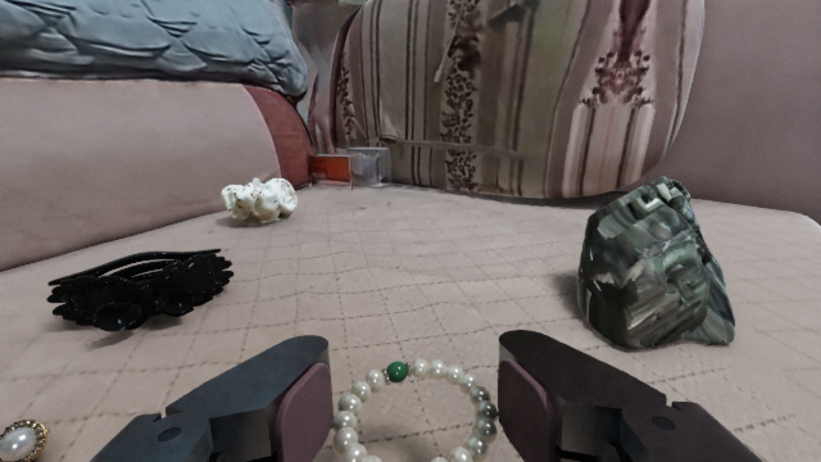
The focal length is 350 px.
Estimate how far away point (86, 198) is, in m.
0.41
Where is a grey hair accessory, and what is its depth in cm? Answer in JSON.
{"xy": [625, 271], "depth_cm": 24.6}
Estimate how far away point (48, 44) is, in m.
0.40
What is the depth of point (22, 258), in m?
0.37
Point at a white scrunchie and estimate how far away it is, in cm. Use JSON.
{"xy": [246, 205], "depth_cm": 42.6}
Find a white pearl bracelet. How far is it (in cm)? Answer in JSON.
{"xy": [343, 421], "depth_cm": 13.5}
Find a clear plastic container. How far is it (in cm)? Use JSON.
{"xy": [373, 170], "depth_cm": 62.3}
